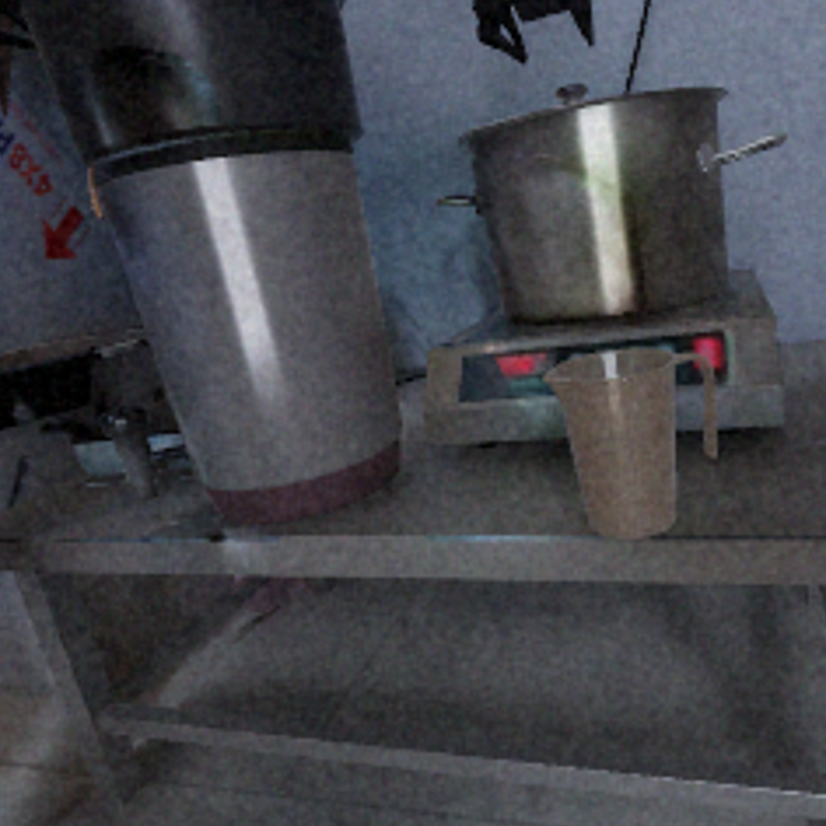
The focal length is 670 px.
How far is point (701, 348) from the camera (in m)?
0.641
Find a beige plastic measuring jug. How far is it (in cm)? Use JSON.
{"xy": [638, 397], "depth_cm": 45.9}
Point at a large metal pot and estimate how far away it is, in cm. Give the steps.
Location: (183, 19)
Opposite edges: (38, 58), (342, 30)
Size in the image = √((342 - 38)² + (58 - 30)²) = 305 px
True size ≈ 23.9 cm
Distance from the camera = focal length × true size / size in the image = 670 × 23.9 / 305 = 52.5 cm
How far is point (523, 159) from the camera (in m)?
0.713
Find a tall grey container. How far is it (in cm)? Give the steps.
Location: (225, 292)
Opposite edges: (203, 137), (267, 524)
Size in the image = √((267 - 203)² + (524 - 137)²) = 392 px
True size ≈ 33.9 cm
Distance from the camera = focal length × true size / size in the image = 670 × 33.9 / 392 = 57.9 cm
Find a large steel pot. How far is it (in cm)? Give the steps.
Location: (593, 246)
Opposite edges: (596, 105), (645, 314)
Size in the image = √((645 - 596)² + (314 - 105)²) = 215 px
True size ≈ 21.8 cm
Distance from the camera = focal length × true size / size in the image = 670 × 21.8 / 215 = 67.9 cm
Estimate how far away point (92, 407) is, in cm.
103.2
